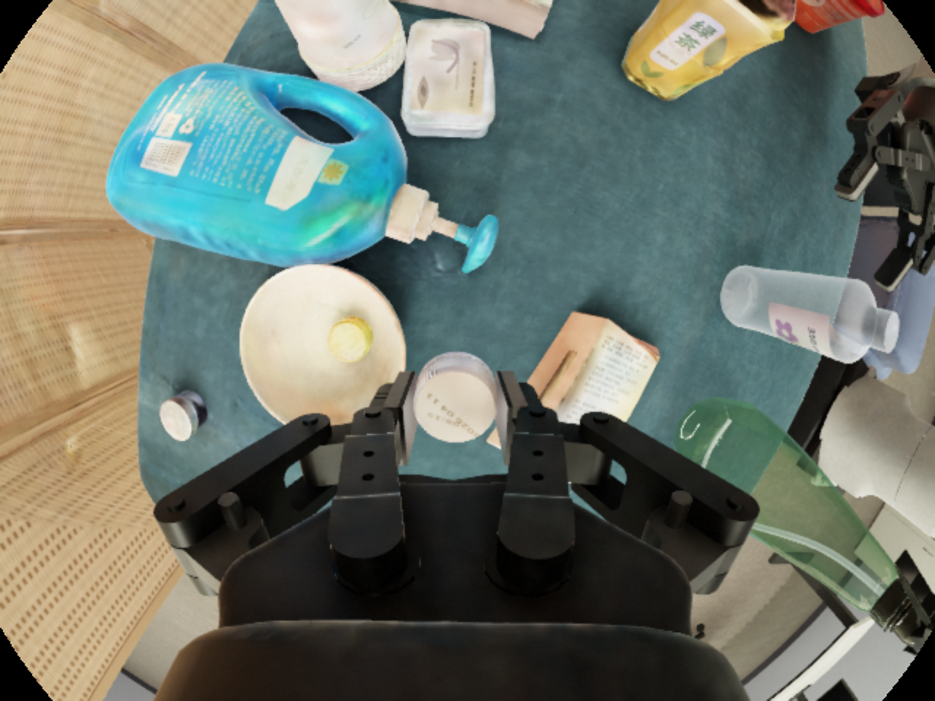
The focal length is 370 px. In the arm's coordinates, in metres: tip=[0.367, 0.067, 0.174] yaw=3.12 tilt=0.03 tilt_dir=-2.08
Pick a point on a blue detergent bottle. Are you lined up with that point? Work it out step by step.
Blue detergent bottle: at (222, 196)
Where the gripper would land: (454, 329)
Gap right in the picture ≈ -0.142 m
Gap up in the picture ≈ 0.101 m
Picture right, in the arm's axes = (cos(yaw), sin(yaw)) = (cos(3.12), sin(3.12)) = (-1.000, 0.022)
Picture up, in the arm's axes = (-sin(yaw), cos(yaw)) = (-0.022, -1.000)
Move = gap right * picture right + gap up * picture up = -0.142 * (-1.000, 0.022) + 0.101 * (-0.022, -1.000) = (0.140, -0.104) m
New position = tip + move = (0.367, 0.067) + (0.140, -0.104) = (0.507, -0.037) m
Length of the move = sqrt(0.140^2 + (-0.104)^2) = 0.174 m
Lined up (within 0.02 m)? 0.174 >= 0.02, so no
